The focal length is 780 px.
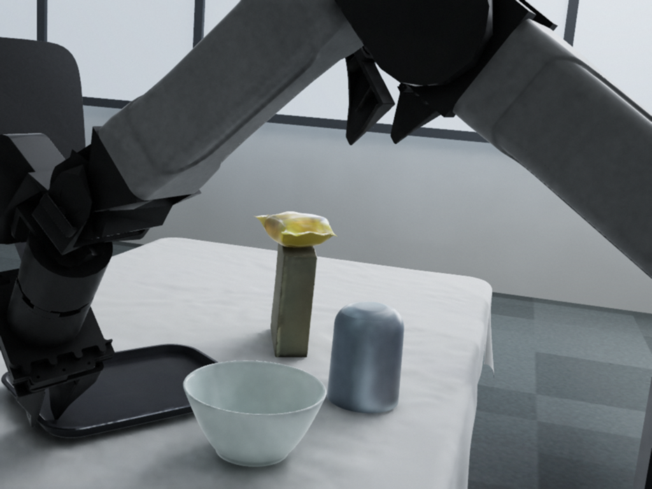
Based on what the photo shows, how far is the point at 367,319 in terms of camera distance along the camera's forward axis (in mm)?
741

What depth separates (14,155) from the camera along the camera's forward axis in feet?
1.783

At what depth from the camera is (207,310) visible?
103.9 cm

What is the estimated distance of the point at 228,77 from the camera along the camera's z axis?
0.446 metres

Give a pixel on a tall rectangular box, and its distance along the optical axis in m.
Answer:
(294,319), 0.876 m

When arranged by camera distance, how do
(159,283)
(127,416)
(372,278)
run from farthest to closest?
(372,278), (159,283), (127,416)

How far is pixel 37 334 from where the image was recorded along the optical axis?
1.918 feet

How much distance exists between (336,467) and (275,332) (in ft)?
0.909

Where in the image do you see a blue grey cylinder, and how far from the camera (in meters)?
(360,380), 0.744 meters

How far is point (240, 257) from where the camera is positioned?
136.1 cm

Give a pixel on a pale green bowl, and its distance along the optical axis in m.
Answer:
[265,393], 0.697 m

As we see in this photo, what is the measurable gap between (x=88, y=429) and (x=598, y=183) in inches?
18.59

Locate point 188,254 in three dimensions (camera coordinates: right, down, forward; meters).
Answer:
(-0.239, 0.017, 1.353)

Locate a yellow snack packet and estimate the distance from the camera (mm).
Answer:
(300, 228), 857 mm

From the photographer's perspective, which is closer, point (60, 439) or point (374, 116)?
point (60, 439)

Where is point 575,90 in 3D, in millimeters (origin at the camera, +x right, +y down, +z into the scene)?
(115, -71, 358)

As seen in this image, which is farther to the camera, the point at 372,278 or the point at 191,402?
the point at 372,278

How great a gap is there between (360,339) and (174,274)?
54.6 cm

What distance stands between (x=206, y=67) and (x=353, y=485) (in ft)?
1.135

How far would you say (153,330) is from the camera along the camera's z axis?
0.941 meters

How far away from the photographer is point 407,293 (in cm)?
120.6
